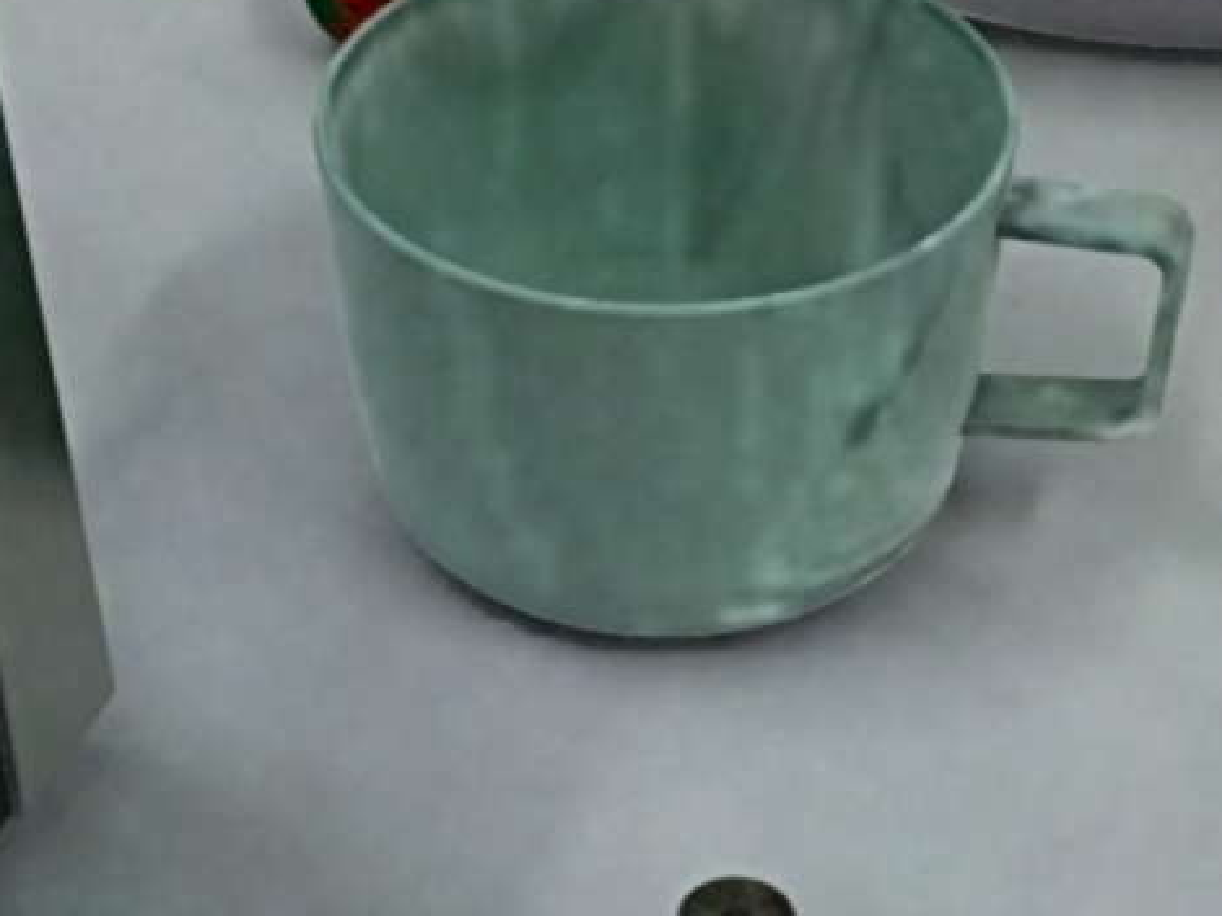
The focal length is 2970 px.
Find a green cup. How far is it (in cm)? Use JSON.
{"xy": [673, 286], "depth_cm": 61.2}
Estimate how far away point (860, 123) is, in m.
0.580
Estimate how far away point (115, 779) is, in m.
0.506
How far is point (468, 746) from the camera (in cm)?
51.1
